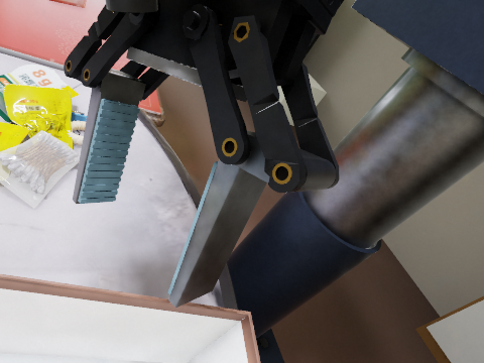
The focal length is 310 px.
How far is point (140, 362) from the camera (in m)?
0.281
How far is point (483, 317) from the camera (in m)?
1.494
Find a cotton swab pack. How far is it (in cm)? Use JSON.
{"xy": [30, 179], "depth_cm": 34.0}
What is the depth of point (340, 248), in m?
0.415
